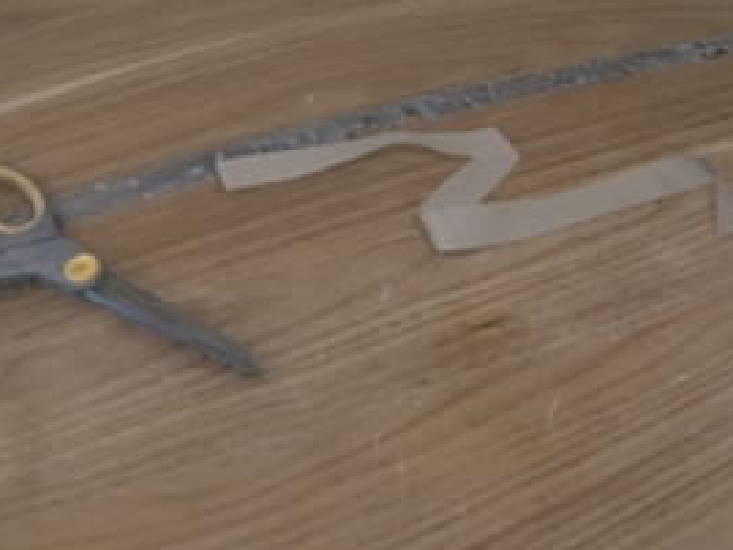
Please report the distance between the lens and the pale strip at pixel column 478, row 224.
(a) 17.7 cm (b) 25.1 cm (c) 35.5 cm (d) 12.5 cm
c

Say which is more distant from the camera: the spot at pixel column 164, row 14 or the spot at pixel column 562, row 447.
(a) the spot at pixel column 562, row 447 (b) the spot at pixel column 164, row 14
b

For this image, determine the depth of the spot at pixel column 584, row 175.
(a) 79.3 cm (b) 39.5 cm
b

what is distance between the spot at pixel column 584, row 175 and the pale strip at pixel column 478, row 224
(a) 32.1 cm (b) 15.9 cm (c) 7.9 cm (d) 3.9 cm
c

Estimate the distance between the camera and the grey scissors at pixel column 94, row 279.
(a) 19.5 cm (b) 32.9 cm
b

